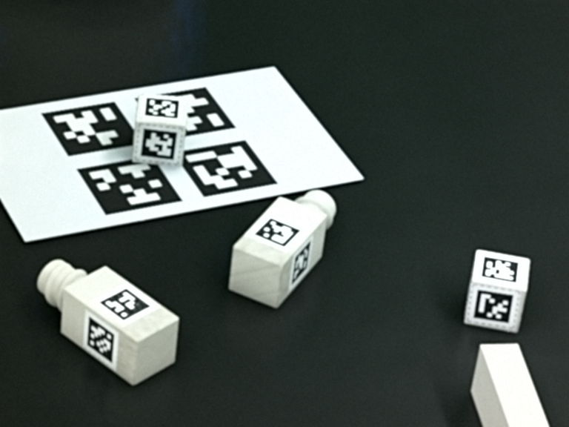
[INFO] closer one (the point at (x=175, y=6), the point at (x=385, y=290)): The point at (x=385, y=290).
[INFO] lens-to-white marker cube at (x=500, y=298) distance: 1.2 metres.
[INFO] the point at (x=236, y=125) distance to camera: 1.3 metres.
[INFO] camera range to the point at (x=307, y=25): 1.4 metres.
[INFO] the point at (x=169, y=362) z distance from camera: 1.1 metres.
